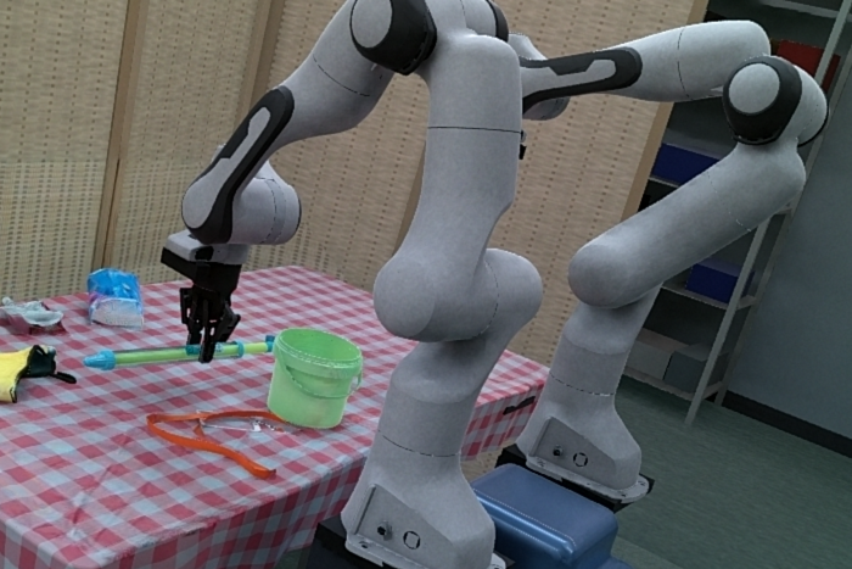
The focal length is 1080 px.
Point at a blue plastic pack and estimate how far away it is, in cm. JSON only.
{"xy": [124, 299], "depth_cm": 192.3}
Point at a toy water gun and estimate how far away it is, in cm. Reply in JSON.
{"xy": [150, 356], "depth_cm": 165.1}
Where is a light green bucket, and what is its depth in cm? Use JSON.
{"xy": [319, 375], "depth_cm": 166.6}
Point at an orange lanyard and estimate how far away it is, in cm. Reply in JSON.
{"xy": [235, 419], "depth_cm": 167.0}
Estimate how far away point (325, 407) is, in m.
1.702
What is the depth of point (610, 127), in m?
2.550
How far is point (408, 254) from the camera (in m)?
1.229
